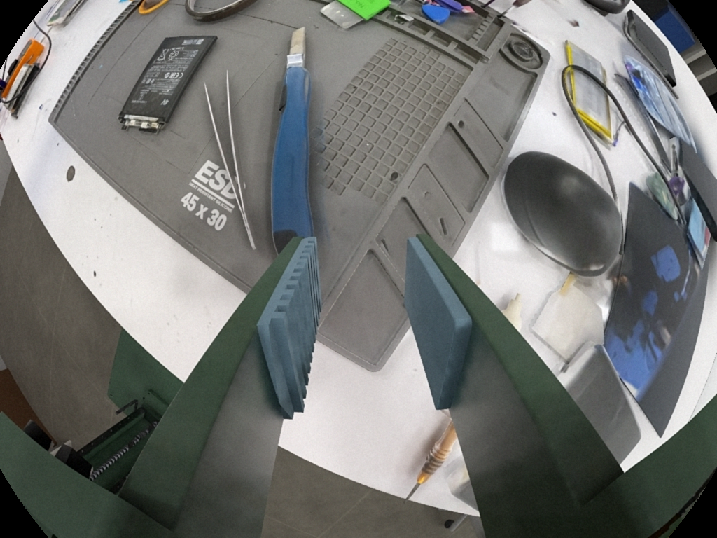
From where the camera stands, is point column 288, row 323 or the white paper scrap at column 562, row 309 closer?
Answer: Point column 288, row 323 is in front.
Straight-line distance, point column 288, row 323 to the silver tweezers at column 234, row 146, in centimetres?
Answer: About 15 centimetres, straight-line.
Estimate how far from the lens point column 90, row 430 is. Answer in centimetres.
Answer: It's roughly 91 centimetres from the lens.
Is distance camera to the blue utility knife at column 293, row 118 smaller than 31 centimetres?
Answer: yes
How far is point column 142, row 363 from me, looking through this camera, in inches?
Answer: It's about 25 inches away.
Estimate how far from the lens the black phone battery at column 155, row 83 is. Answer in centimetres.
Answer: That's 15 centimetres.
